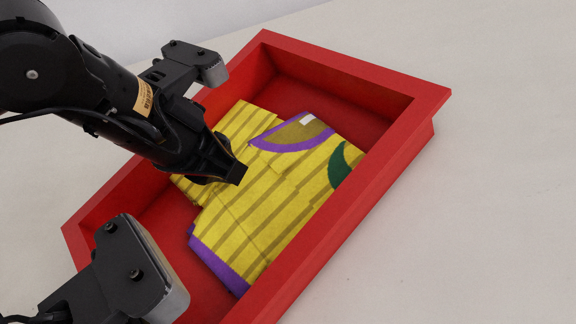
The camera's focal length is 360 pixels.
20 inches — is point (196, 20) closer than that to the camera?
A: Yes
B: No
B
So how far is point (196, 20) from point (514, 61)?
A: 9.3 inches
B: 20.1 inches
C: 2.0 inches
D: 4.3 inches
B
Need depth of point (229, 131) from the camera.
A: 18.7 inches
B: 48.4 inches
C: 30.0 inches
A
Quick one: point (435, 6) nearer the lens than point (514, 61)?
A: Yes
B: No
B
nearer the camera? point (34, 127) or point (160, 195)
A: point (160, 195)
B: point (34, 127)
A
Range to point (543, 282)?
A: 10.5 inches
B: 6.0 inches
A
I'd like to know the distance between point (543, 282) and point (229, 131).
A: 9.2 inches
B: 6.0 inches
C: 14.3 inches
C
Point (34, 127) from point (160, 195), distance?
A: 20.0 inches
B: 34.8 inches
A
